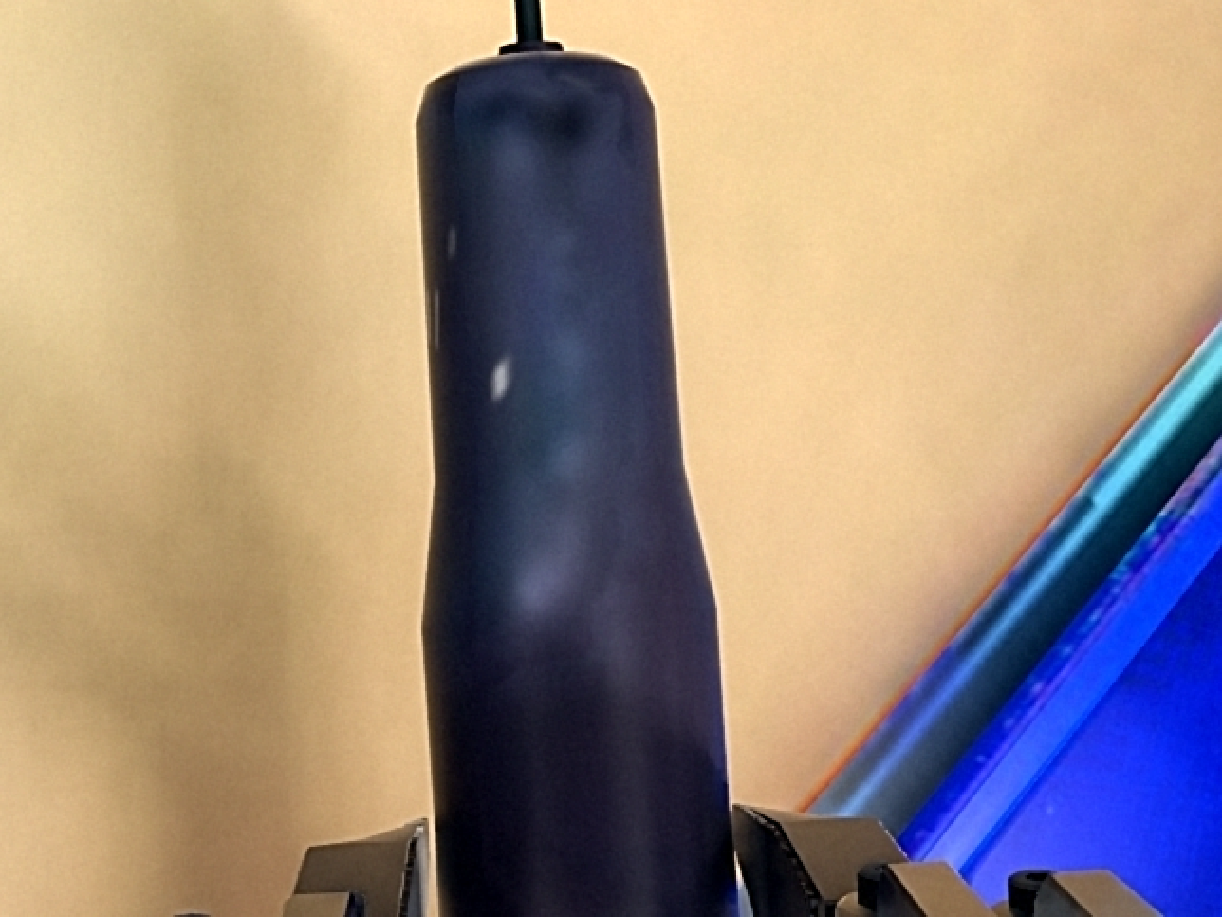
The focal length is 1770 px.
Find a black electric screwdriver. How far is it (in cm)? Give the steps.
Position in the image: (604, 600)
Endpoints: (429, 389), (677, 374)
Apparent span = √((677 − 429)² + (389 − 374)²) = 248 px
Real span ≈ 3.0 cm
Depth = focal length × real span / apparent span = 1770 × 3.0 / 248 = 21.4 cm
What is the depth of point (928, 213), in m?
0.313
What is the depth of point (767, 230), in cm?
30.4
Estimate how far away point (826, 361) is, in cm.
30.6
